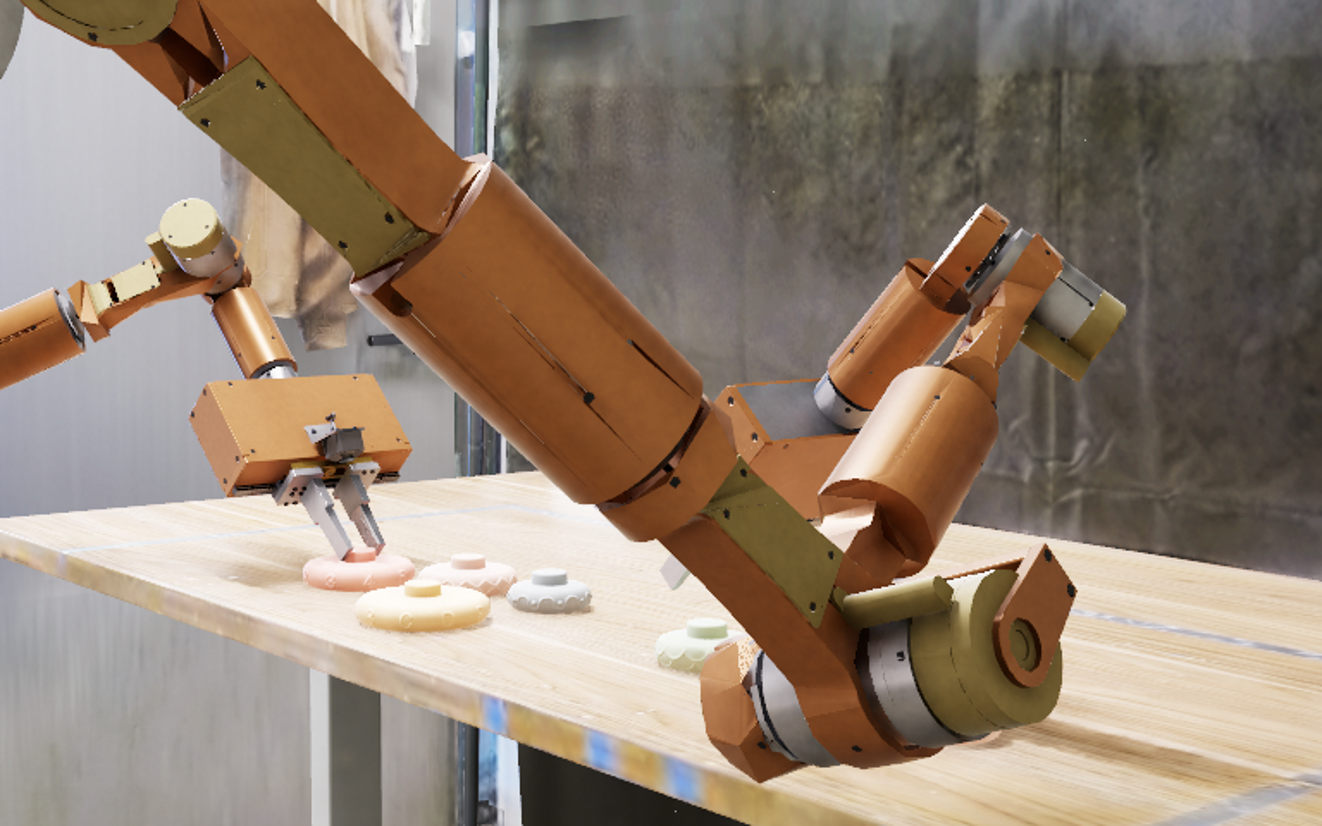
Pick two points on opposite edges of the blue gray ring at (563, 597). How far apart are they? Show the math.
True span ~ 5.9 cm
Edge pixels: (509, 591), (590, 591)
Apparent span = 590 - 509 = 81 px
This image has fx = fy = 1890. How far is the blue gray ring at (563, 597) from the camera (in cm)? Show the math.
Distance = focal length * true span / apparent span = 1890 * 5.9 / 81 = 137.7 cm
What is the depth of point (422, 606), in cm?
129.2
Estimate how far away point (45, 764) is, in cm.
308.1
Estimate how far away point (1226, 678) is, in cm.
117.3
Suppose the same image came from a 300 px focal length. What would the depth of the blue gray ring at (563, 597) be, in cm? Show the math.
Distance = focal length * true span / apparent span = 300 * 5.9 / 81 = 21.9 cm
